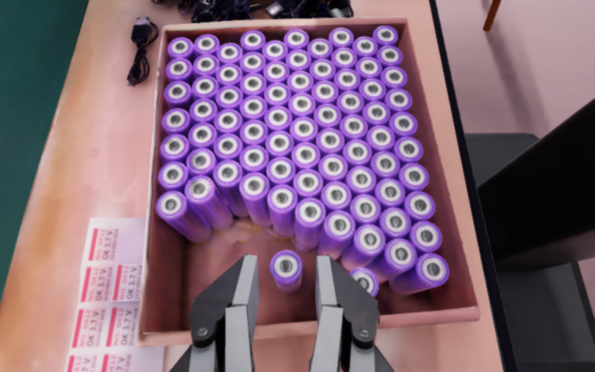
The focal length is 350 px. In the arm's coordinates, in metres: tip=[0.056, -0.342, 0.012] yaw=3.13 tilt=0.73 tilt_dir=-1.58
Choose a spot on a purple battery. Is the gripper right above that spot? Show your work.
Purple battery: pixel (289, 273)
Going straight down, the gripper lands at: (288, 282)
Gap right in the picture ≈ 0.001 m
Gap up in the picture ≈ 0.005 m
Picture right, in the arm's axes = (cos(yaw), sin(yaw)) = (cos(3.13), sin(3.13)) = (-1.000, 0.012)
Picture up, in the arm's axes = (-sin(yaw), cos(yaw)) = (-0.012, -1.000)
Move = gap right × picture right + gap up × picture up = 0.001 × (-1.000, 0.012) + 0.005 × (-0.012, -1.000) = (-0.001, -0.005) m
New position = tip + move = (0.056, -0.342) + (-0.001, -0.005) = (0.055, -0.347) m
Length of the move = √((-0.001)² + (-0.005)²) = 0.005 m
Lined up (within 0.02 m)? 0.005 < 0.02, so yes
